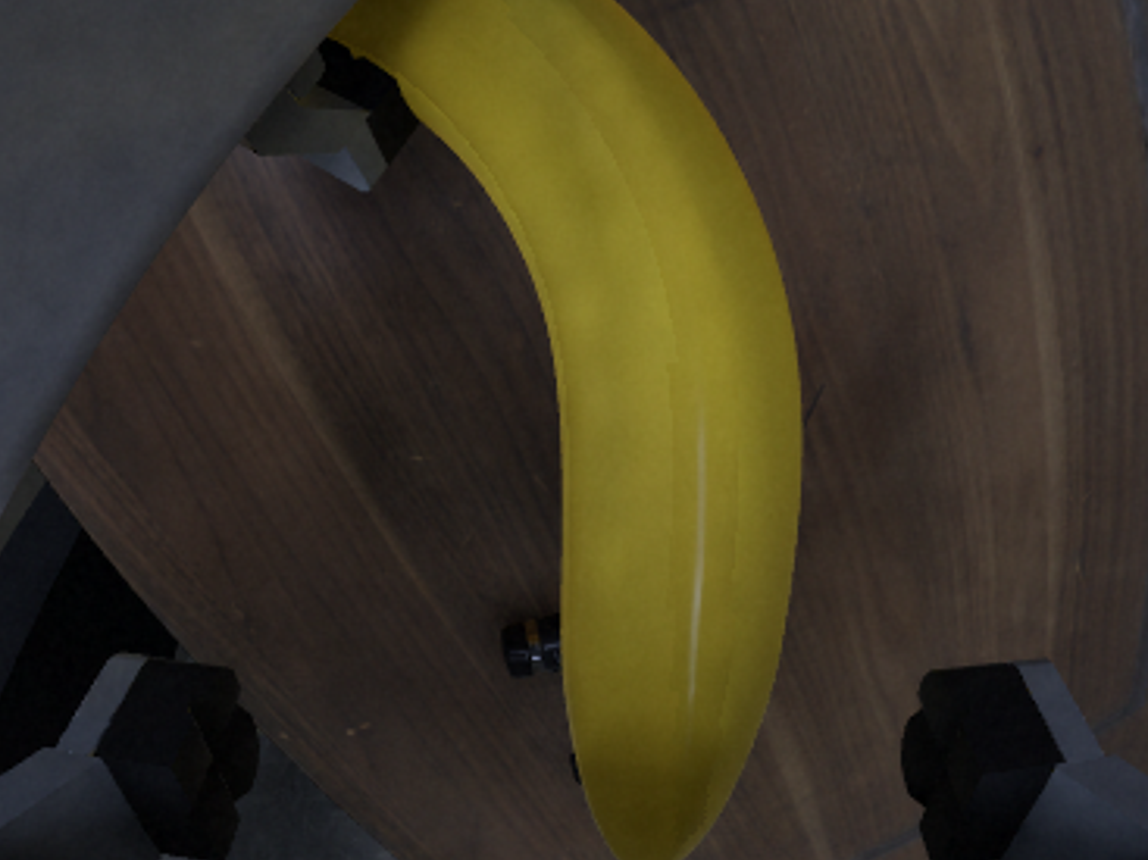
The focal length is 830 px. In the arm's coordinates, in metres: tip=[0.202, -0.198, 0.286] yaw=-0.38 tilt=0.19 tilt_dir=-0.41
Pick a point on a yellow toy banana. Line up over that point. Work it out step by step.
Yellow toy banana: pixel (627, 267)
Where the gripper would land: (473, 236)
Gap right in the picture ≈ 0.013 m
Gap up in the picture ≈ 0.041 m, ignoring height (the point only appears below the landing spot because of the viewpoint)
Picture right, in the arm's axes = (cos(yaw), sin(yaw)) = (cos(-0.38), sin(-0.38)) = (0.929, -0.371)
Picture up, in the arm's axes = (-sin(yaw), cos(yaw)) = (0.371, 0.929)
Move = gap right · picture right + gap up · picture up = 0.013 · (0.929, -0.371) + 0.041 · (0.371, 0.929) = (0.027, 0.033) m
Goal = tip + move = (0.202, -0.198) + (0.027, 0.033) = (0.229, -0.165) m
Length of the move = √(0.027² + 0.033²) = 0.043 m
Lined up already (within 0.02 m)? 0.043 ≥ 0.02, so no
